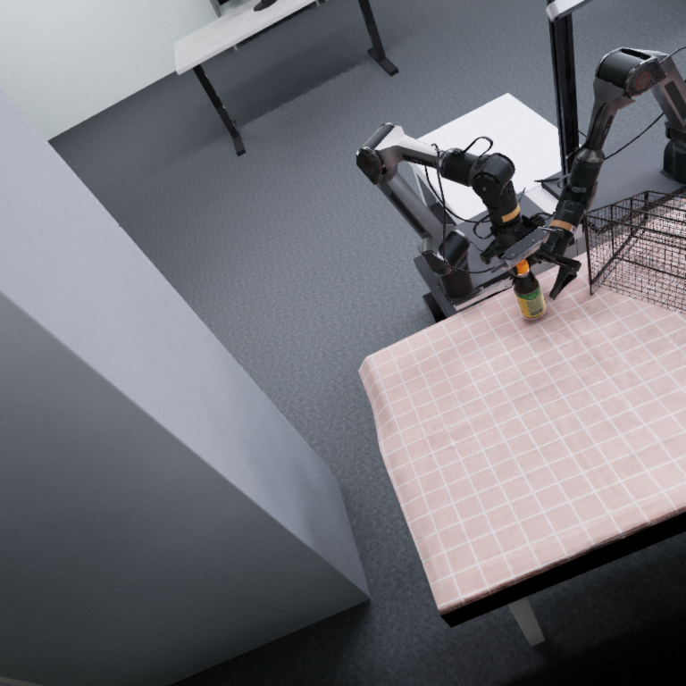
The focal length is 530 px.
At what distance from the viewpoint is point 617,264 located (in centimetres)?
116.3

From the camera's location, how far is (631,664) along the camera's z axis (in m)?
1.36

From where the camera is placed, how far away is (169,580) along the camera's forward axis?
1.28m

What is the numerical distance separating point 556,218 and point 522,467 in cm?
55.5

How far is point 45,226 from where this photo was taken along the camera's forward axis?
2.774 feet

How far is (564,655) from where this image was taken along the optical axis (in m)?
1.42

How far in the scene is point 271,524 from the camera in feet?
4.03

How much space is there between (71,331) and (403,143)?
685 mm

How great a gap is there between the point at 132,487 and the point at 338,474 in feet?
3.64

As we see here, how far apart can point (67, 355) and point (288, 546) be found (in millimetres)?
784

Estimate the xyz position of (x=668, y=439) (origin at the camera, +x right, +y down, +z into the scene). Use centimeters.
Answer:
(57.6, 17.0, 94.0)

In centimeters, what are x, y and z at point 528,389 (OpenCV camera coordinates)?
(38.5, 9.5, 110.2)

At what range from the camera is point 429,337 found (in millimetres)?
1289

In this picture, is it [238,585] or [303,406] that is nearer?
[238,585]

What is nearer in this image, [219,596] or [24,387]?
[24,387]

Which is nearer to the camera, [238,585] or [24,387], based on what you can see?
[24,387]

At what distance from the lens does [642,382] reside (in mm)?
1022
